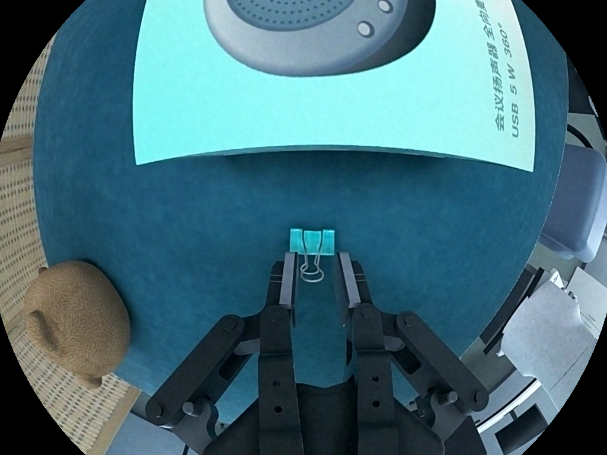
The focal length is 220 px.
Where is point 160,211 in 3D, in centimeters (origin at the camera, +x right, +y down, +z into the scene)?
(-11.9, -1.4, 15.3)

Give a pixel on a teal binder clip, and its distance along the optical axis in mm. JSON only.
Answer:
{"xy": [313, 244], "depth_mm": 153}

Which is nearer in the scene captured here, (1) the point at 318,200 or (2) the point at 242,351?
(2) the point at 242,351

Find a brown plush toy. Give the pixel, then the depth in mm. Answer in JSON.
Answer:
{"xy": [79, 302], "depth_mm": 122}

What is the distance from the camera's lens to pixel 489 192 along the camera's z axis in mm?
146

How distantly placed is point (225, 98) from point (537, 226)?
0.333 meters

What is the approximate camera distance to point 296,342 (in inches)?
7.97

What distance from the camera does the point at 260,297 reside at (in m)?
0.181

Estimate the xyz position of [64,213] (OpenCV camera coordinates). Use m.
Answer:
(-0.297, -0.017, 0.152)

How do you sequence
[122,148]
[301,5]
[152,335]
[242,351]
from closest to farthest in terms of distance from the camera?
1. [301,5]
2. [242,351]
3. [122,148]
4. [152,335]

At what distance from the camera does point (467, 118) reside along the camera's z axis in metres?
0.053

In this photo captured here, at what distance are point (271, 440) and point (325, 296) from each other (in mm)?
144

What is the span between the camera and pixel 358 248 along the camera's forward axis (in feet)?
0.538

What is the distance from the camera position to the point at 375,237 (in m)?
0.161

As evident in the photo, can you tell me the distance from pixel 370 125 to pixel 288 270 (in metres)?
0.077

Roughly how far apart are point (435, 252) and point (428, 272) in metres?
0.020

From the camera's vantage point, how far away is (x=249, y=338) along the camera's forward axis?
8.0cm

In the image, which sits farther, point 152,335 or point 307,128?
point 152,335

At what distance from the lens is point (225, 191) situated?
148mm
